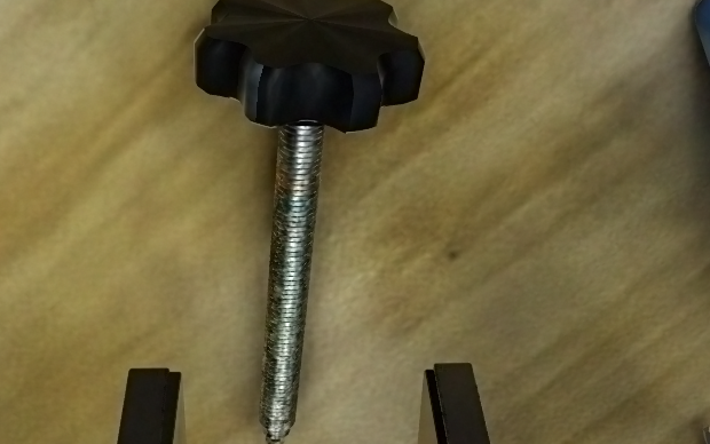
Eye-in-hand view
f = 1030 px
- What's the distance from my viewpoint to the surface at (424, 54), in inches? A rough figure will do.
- It's roughly 6 inches from the lens.
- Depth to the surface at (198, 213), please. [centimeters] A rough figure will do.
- 19 centimeters, roughly.
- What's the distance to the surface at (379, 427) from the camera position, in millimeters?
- Around 224 millimeters.
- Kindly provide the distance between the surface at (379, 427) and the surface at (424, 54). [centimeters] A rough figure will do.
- That's roughly 10 centimeters.
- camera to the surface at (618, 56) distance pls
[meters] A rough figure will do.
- Approximately 0.19 meters.
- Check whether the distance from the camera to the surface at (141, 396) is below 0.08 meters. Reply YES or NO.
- NO
